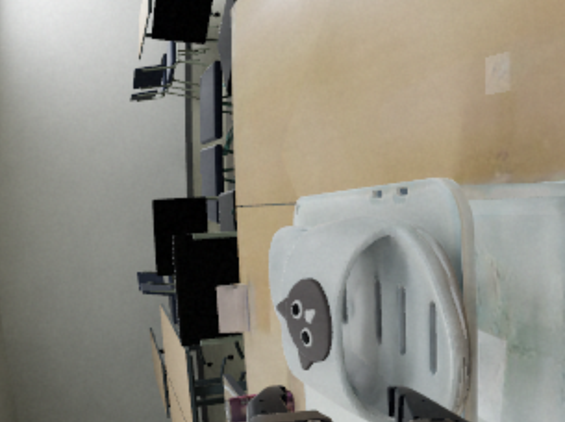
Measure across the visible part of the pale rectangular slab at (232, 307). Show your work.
True size ≈ 12.1 cm
Edges: (231, 285), (234, 332)
Apparent size = sqrt((234 - 231)^2 + (332 - 285)^2) = 47 px
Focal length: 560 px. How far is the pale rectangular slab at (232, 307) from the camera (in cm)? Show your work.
Depth = focal length * true size / apparent size = 560 * 12.1 / 47 = 144.2 cm
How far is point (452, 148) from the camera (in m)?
0.54
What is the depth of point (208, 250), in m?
2.06
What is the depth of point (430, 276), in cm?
23.9
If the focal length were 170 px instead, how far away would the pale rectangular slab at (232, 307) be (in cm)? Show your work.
Depth = focal length * true size / apparent size = 170 * 12.1 / 47 = 43.8 cm
